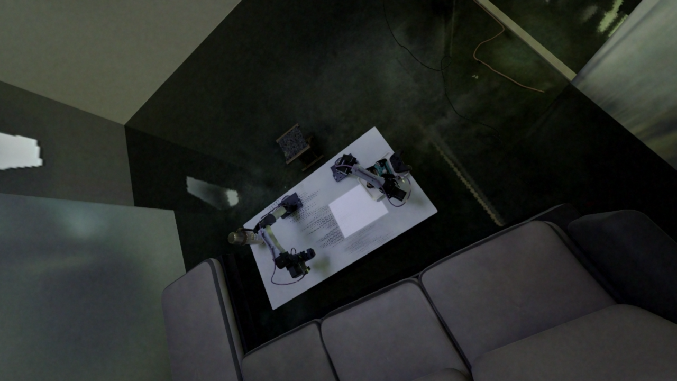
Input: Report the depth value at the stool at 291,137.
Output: About 6.7 feet
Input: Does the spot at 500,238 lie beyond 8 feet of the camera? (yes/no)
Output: No
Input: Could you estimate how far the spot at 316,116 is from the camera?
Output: About 7.7 feet
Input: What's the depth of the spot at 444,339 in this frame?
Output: About 4.0 feet
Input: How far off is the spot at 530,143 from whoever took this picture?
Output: About 5.1 feet
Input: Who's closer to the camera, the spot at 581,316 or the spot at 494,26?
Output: The spot at 581,316
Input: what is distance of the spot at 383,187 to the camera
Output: About 3.6 feet
